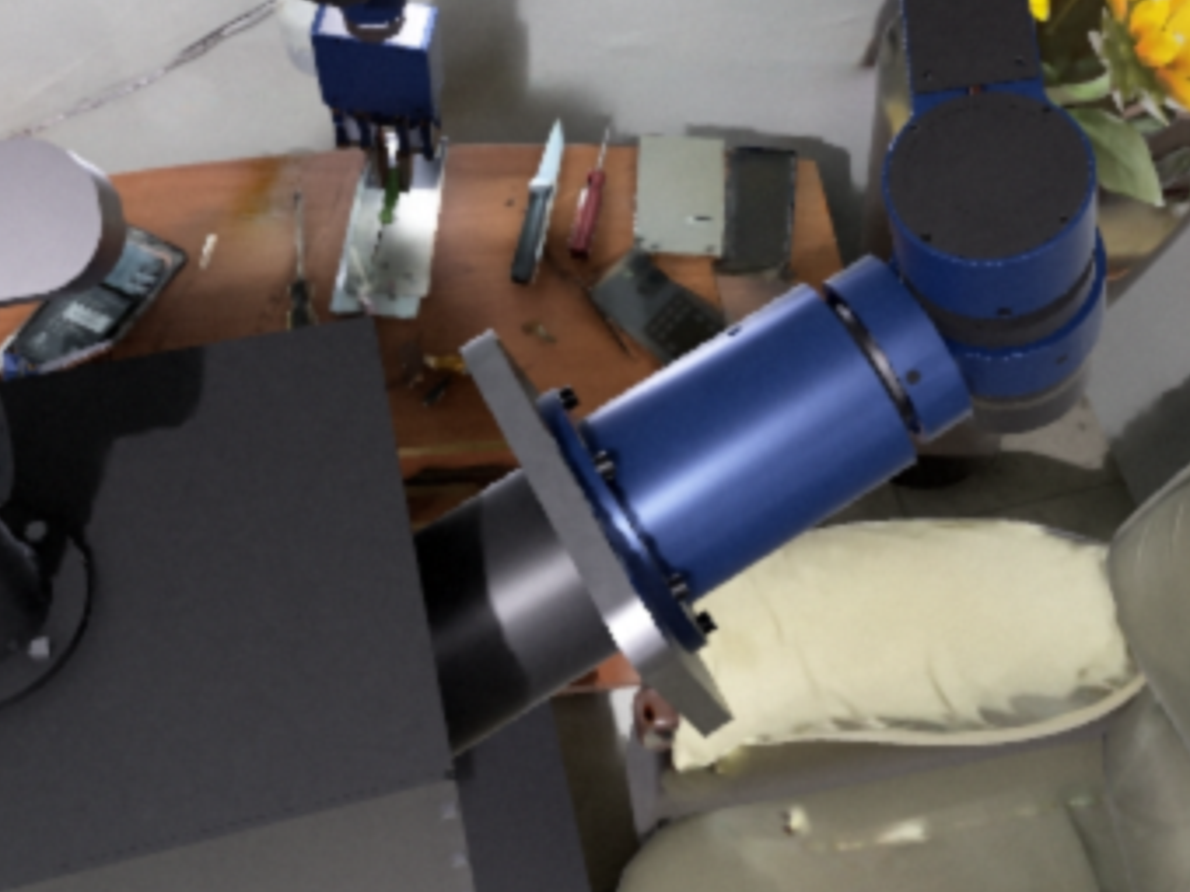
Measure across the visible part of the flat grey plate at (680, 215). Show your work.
Physical size: about 7.3 cm
Opposite edges: (637, 193), (724, 198)
Size in pixels = sqrt((724 - 637)^2 + (198 - 193)^2) = 87 px
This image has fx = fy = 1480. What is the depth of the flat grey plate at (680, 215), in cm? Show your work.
Depth = focal length * physical size / size in pixels = 1480 * 7.3 / 87 = 124.2 cm
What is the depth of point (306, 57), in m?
1.310
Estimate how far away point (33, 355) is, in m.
1.093
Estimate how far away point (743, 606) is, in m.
1.226
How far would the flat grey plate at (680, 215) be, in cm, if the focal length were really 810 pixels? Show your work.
Depth = focal length * physical size / size in pixels = 810 * 7.3 / 87 = 68.0 cm
